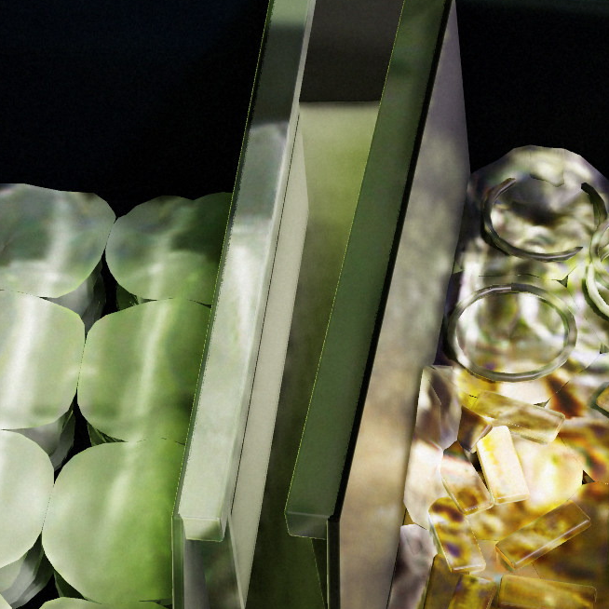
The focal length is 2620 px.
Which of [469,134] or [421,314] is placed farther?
[469,134]

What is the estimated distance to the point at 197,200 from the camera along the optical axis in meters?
0.691

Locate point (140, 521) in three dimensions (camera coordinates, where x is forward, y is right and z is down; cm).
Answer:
(61.2, -3.8, 5.1)

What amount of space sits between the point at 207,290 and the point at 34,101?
0.081m

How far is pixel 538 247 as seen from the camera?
0.664 meters

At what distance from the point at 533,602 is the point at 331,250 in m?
0.152

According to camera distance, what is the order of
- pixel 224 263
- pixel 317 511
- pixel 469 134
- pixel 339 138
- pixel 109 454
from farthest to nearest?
pixel 339 138
pixel 469 134
pixel 109 454
pixel 224 263
pixel 317 511

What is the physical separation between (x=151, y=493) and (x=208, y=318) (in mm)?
58

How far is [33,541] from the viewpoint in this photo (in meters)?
0.607

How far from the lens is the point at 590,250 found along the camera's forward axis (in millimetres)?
658

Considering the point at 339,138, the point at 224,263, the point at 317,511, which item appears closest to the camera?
the point at 317,511

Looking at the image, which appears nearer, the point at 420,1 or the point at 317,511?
the point at 317,511

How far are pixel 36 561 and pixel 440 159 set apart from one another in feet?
0.450

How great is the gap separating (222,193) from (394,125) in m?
0.090

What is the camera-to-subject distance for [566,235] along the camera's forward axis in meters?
0.666

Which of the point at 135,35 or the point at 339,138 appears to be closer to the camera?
the point at 135,35

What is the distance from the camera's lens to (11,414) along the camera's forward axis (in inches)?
25.04

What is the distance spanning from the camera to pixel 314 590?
0.637 metres

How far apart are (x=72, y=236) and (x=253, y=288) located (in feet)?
0.358

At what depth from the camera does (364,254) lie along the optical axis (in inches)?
22.97

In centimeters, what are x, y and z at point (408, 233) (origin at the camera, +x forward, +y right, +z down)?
(59.6, 2.4, -1.6)

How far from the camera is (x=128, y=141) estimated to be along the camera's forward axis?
70.7 cm

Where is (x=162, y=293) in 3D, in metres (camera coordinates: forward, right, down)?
(0.658, -0.036, -0.003)
